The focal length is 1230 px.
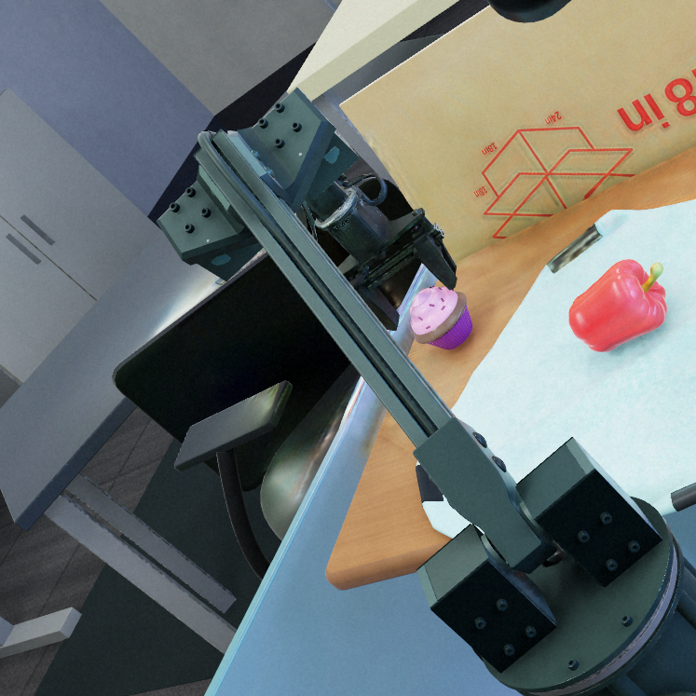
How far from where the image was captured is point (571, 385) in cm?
82.4

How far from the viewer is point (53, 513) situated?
6.089 ft

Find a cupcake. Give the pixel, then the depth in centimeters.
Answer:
(432,307), 96.4 centimeters

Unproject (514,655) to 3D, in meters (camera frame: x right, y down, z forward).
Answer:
(0.070, 0.130, 0.518)

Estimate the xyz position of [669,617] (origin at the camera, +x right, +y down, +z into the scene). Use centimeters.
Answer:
(12.9, 10.8, 49.2)

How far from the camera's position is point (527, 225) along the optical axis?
3.449 feet

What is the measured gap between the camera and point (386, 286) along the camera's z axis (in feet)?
5.845

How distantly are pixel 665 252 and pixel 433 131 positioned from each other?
262 millimetres

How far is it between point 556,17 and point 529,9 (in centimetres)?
61.2

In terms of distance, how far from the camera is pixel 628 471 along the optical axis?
0.718 metres

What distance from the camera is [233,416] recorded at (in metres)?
1.455

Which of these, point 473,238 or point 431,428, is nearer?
point 431,428

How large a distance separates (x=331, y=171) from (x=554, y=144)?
1.244 feet

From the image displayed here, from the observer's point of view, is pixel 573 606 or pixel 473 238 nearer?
pixel 573 606

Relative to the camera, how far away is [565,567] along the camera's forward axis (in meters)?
0.540

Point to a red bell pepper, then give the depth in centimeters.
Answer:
[598,316], 78.9 centimeters

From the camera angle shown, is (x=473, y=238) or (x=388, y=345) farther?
(x=473, y=238)

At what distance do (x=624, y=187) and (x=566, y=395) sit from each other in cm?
22.8

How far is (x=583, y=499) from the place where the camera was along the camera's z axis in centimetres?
49.5
